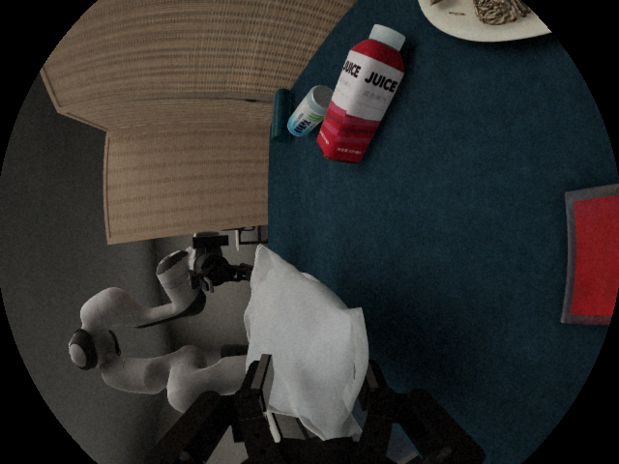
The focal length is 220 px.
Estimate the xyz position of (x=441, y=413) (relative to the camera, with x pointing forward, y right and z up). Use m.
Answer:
(0.063, 0.063, -0.086)

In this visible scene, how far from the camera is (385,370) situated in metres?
0.242

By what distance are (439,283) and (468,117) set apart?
0.156 m

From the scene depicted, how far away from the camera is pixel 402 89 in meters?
0.199

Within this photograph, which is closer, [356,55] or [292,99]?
[356,55]

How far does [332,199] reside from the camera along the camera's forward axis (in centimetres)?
38.3

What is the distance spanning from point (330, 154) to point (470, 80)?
190mm

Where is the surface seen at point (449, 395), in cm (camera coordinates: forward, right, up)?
(14.2, 14.2, -16.7)

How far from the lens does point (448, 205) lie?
0.551ft

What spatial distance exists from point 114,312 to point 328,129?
0.658 metres

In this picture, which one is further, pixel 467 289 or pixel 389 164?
pixel 389 164

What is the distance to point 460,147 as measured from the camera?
14.7 cm

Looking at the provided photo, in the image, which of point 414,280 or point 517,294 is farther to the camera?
point 414,280

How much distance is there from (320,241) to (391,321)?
0.230 meters

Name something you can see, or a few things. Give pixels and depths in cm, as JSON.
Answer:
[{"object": "drink can", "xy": [315, 97], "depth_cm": 32.0}, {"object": "juice bottle", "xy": [342, 138], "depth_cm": 24.9}, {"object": "white bag", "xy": [322, 383], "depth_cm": 9.4}]

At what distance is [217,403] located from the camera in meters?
0.077

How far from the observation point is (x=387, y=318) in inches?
9.77

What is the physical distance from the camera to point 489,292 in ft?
0.415
